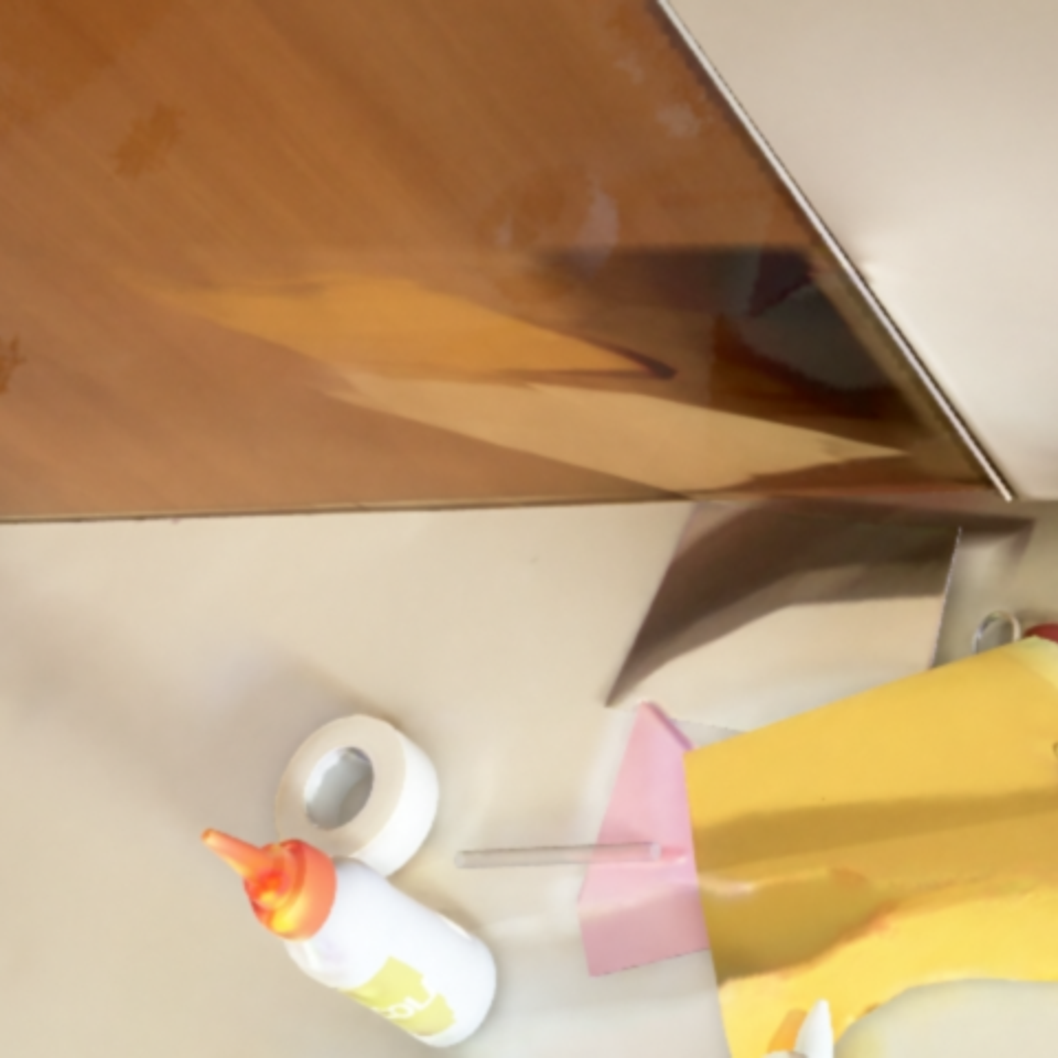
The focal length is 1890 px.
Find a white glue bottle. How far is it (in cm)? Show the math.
Location: (358, 959)
Edges: (366, 1007), (424, 906)
Span in the image = sqrt((424 - 366)**2 + (1007 - 906)**2) = 116 px
Actual span ~ 4.3 cm
Depth = focal length * actual span / span in the image = 1890 * 4.3 / 116 = 70.1 cm
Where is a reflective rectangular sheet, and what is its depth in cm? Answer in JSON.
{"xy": [854, 620], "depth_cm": 70.9}
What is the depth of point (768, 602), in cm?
74.1
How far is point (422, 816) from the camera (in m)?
0.782
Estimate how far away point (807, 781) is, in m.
0.681
